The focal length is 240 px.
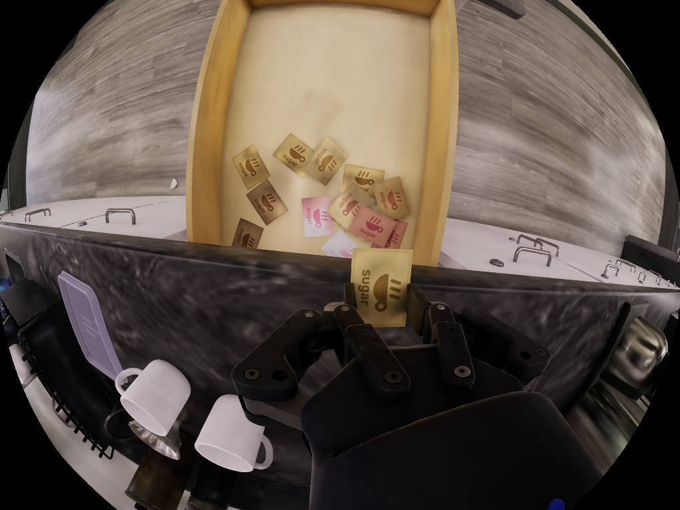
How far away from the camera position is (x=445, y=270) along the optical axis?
0.234 metres

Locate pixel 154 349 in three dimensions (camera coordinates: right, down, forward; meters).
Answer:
(-0.265, 0.135, 0.247)

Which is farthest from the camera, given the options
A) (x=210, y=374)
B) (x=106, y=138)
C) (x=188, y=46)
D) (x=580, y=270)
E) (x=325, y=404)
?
(x=106, y=138)

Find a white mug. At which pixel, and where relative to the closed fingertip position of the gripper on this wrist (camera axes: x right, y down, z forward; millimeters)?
(232,444), offset (-150, 185, 18)

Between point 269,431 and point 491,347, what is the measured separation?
35.2 cm

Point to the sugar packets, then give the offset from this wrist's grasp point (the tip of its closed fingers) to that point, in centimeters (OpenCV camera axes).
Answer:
(390,196), offset (4.3, -11.3, 15.9)

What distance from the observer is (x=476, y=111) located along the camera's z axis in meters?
0.882

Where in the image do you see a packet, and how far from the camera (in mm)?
(375, 174), 324 mm

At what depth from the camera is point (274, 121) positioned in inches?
11.96

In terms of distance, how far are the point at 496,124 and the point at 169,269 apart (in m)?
1.375

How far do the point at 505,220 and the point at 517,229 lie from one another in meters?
0.110

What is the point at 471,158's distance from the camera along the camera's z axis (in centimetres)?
95.9

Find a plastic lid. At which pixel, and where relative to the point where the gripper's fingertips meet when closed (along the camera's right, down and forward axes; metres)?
[93,327], offset (-0.472, 0.102, 0.076)

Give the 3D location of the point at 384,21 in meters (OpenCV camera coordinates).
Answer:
(0.071, -0.377, 0.245)

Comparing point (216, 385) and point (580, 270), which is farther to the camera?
point (580, 270)

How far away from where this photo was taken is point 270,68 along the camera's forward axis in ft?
0.906

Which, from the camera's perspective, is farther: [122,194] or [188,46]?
[122,194]

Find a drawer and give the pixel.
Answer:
[386, 114]

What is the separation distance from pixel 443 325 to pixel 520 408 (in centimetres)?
6.8

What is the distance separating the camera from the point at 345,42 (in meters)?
0.262

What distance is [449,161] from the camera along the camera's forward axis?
242 mm

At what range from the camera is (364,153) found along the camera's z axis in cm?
31.8
